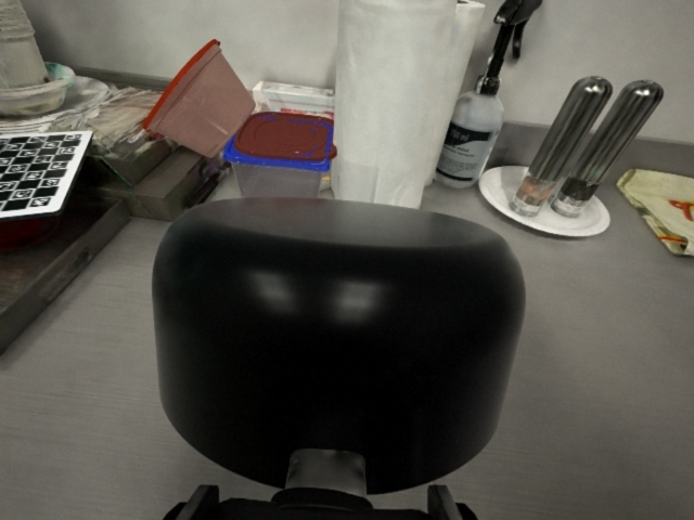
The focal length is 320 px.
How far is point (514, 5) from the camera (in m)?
0.454
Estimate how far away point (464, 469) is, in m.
0.287
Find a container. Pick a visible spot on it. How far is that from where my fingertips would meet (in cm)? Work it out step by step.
Where the fingertips would meet: pixel (325, 487), depth: about 13.6 cm
Container: pixel (214, 121), depth: about 48.2 cm
Forward = object depth - fingertip depth = 48.2 - 13.6 = 34.6 cm
Right of the fingertips: about -18.9 cm
Down from the fingertips: about -30.2 cm
Distance = sqrt(forward^2 + right^2 + down^2) = sqrt(34.6^2 + (-18.9)^2 + (-30.2)^2) = 49.7 cm
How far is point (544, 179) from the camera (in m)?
0.527
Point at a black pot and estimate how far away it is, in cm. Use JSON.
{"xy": [341, 382], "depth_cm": 12.4}
